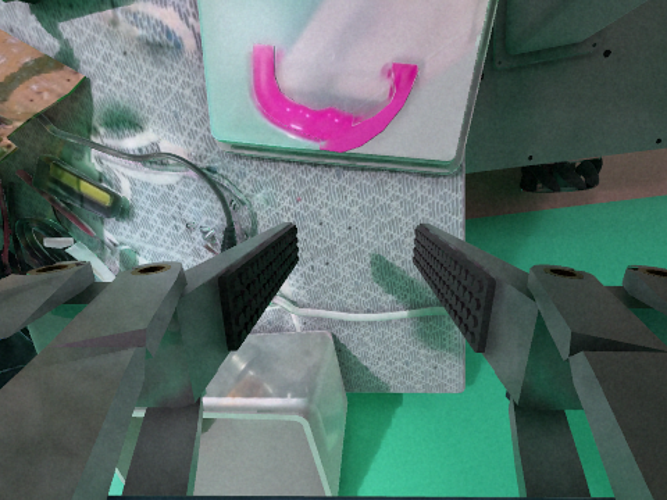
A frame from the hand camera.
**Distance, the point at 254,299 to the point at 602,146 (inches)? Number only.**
28.7

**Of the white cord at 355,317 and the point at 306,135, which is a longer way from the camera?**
white cord at 355,317

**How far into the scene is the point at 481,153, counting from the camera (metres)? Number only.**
0.525

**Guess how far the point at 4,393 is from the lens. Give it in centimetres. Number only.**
2.3

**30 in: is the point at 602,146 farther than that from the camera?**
no

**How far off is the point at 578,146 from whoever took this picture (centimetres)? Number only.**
48.0

